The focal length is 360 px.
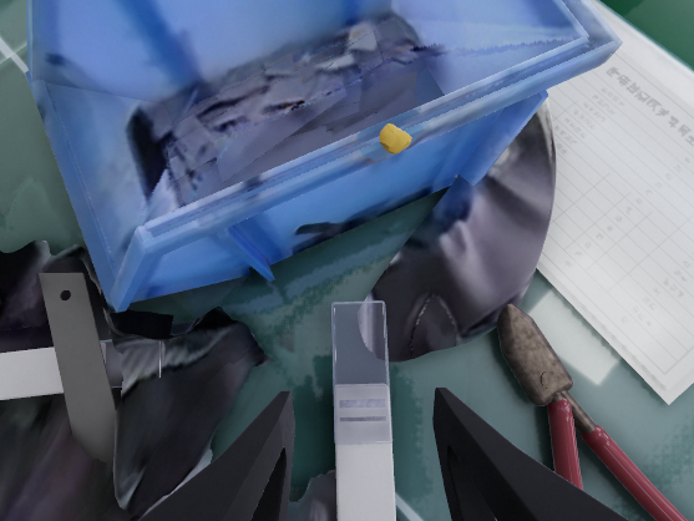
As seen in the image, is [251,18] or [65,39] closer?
[65,39]

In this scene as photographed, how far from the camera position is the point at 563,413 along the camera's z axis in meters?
0.141

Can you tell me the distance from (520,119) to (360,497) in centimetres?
14.4

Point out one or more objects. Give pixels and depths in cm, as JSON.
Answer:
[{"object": "flat grey metal strip", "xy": [82, 337], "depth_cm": 14.5}, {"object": "red handled pliers", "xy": [553, 384], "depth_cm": 14.3}, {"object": "printed paper sheet", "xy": [636, 365], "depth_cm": 15.2}, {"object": "white knife blade pack", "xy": [354, 377], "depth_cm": 14.2}]

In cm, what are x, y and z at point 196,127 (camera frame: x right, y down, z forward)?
(-7.2, -6.3, 17.1)

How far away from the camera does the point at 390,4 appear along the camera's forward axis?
0.617ft

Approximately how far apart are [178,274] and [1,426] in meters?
0.106

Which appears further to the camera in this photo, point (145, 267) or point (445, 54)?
point (445, 54)

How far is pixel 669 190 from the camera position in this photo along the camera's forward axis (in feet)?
0.555

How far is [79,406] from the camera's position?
0.139 meters

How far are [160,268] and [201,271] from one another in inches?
0.82

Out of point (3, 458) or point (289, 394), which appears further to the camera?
point (3, 458)

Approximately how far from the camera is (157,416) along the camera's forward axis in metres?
0.133

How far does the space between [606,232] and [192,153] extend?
19.0cm

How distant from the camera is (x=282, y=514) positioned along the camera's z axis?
8.5cm

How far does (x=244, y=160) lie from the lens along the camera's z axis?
0.534 ft

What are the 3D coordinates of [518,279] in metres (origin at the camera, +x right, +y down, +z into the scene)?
(0.070, 0.008, 0.149)

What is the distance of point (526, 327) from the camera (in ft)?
0.489
